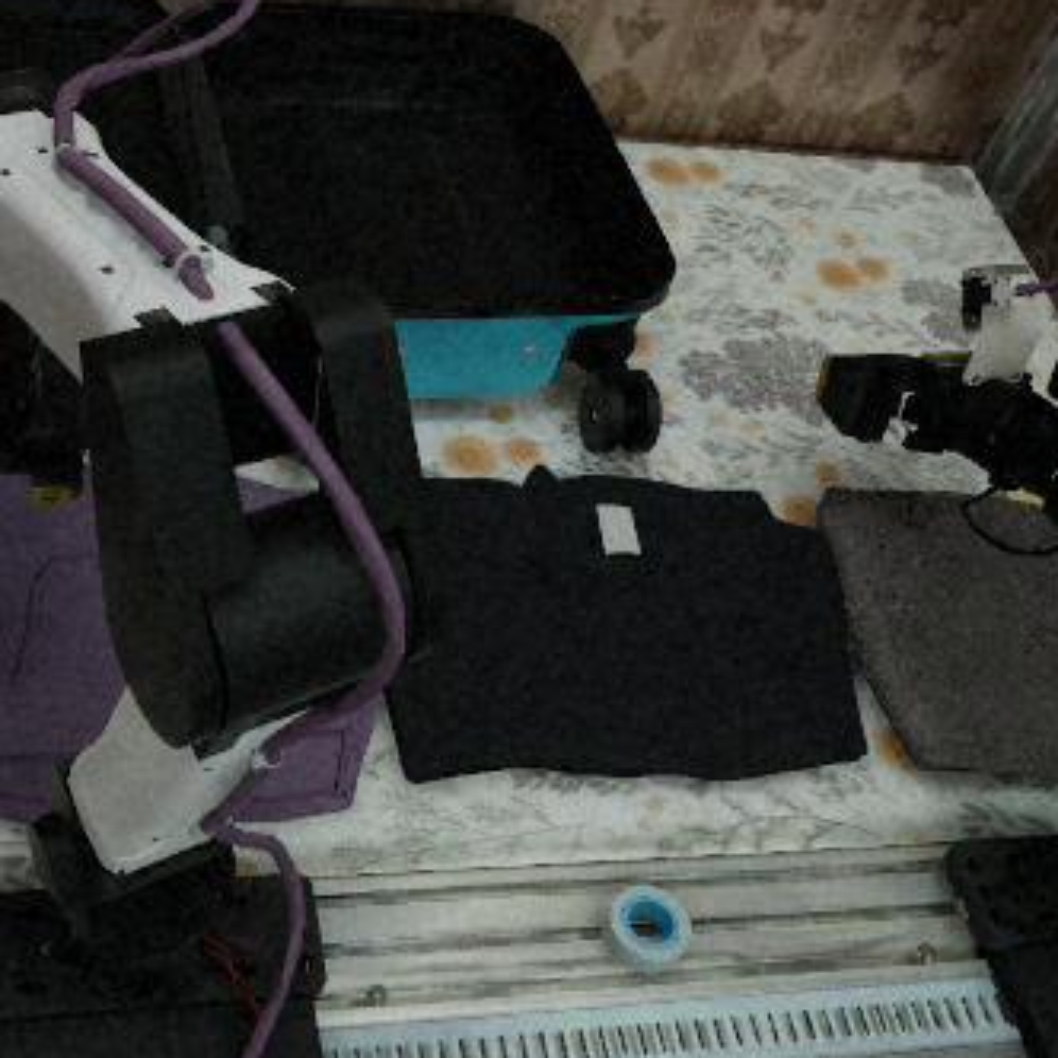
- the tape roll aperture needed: 48 mm
